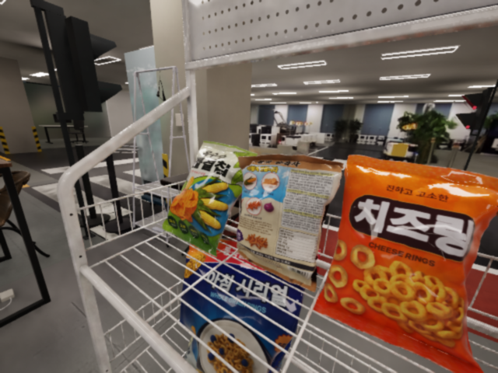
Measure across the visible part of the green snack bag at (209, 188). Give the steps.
Actual size ~ 21.9 cm
Endpoints: (189, 242), (227, 144)
Apparent size = sqrt((227 - 189)**2 + (242 - 144)**2) = 105 px
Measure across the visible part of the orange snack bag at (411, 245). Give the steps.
Actual size ~ 21.8 cm
Endpoints: (397, 346), (423, 164)
Apparent size = sqrt((423 - 397)**2 + (346 - 164)**2) = 184 px
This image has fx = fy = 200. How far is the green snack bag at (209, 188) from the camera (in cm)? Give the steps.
Depth = focal length * actual size / apparent size = 200 * 21.9 / 105 = 41.7 cm
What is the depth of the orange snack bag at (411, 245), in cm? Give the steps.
Depth = focal length * actual size / apparent size = 200 * 21.8 / 184 = 23.7 cm
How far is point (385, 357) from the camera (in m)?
1.063
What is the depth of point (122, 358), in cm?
101.3
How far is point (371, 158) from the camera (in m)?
0.292
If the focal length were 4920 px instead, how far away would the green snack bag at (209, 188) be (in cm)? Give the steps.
Depth = focal length * actual size / apparent size = 4920 * 21.9 / 105 = 1026.2 cm
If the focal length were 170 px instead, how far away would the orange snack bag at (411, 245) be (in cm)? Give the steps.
Depth = focal length * actual size / apparent size = 170 * 21.8 / 184 = 20.1 cm
